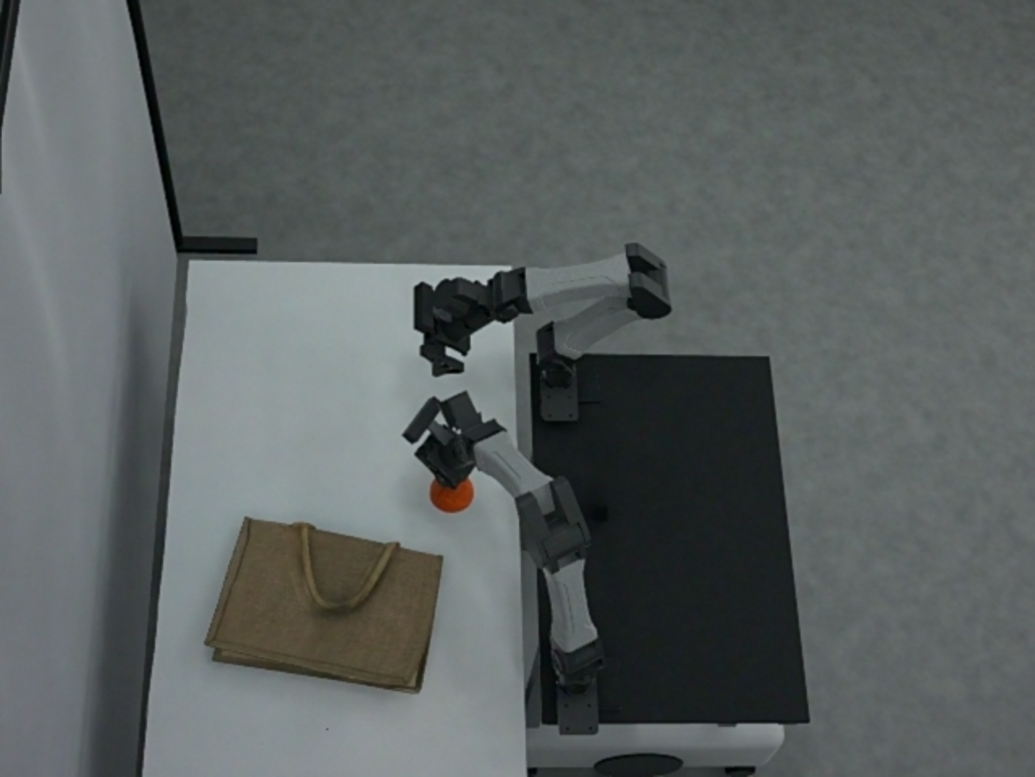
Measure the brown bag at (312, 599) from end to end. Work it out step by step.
True size ≈ 38.5 cm
Edges: (223, 585), (433, 620)
Size in pixels = sqrt((433 - 223)^2 + (620 - 585)^2) = 213 px
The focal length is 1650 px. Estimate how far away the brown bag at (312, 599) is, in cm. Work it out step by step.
Depth = focal length * true size / size in pixels = 1650 * 38.5 / 213 = 298.2 cm
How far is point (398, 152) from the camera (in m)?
4.431
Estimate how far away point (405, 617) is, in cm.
299.8
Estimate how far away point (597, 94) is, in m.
4.575
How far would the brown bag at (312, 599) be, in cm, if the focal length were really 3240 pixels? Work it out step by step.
Depth = focal length * true size / size in pixels = 3240 * 38.5 / 213 = 585.6 cm
